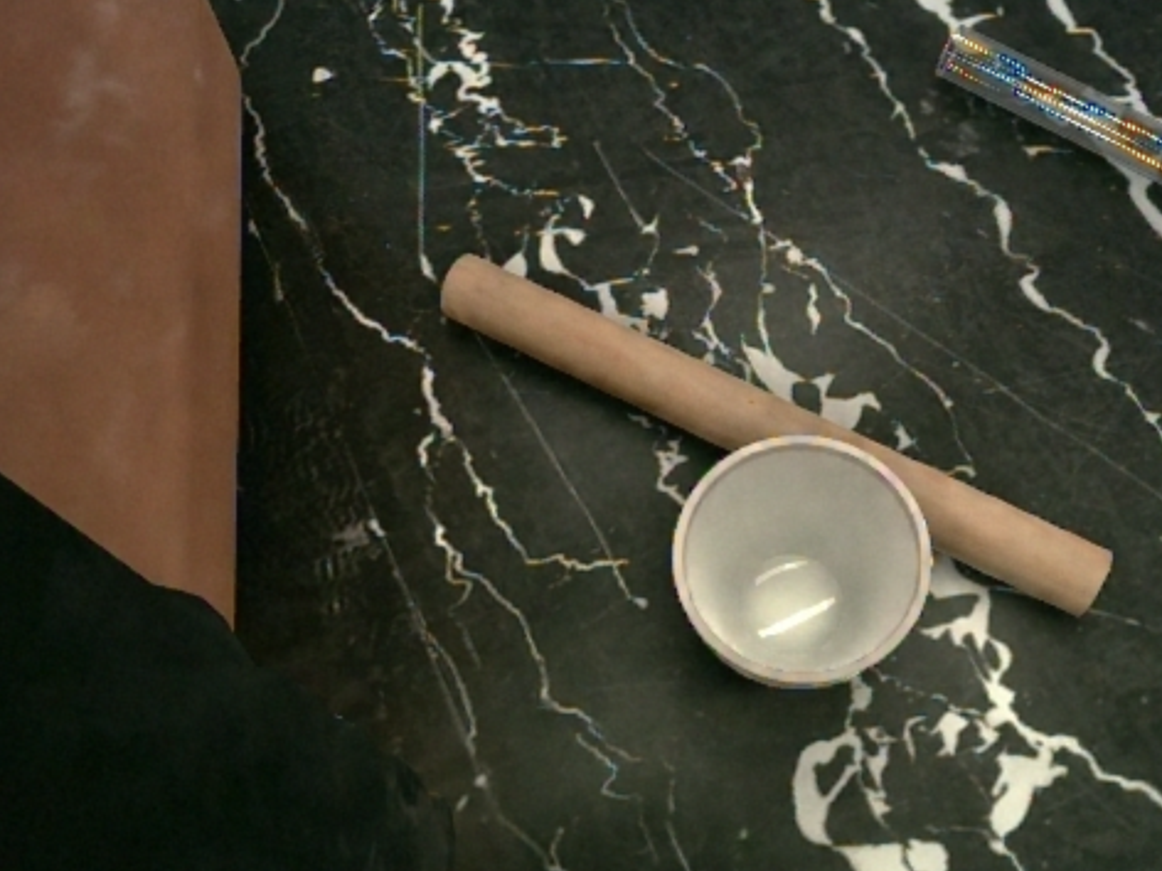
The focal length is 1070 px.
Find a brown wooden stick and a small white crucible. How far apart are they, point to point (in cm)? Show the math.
Brown wooden stick: pixel (515, 323), depth ≈ 22.7 cm
Small white crucible: pixel (835, 574), depth ≈ 22.2 cm
Gap across the image ≈ 8.6 cm
Depth gap = 22.7 - 22.2 = 0.5 cm
Straight-line distance = sqrt(gap across the image^2 + depth gap^2) = sqrt(8.6^2 + 0.5^2) = 8.6 cm
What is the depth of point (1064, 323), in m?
0.242
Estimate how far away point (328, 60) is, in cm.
26.3
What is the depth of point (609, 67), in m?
0.262
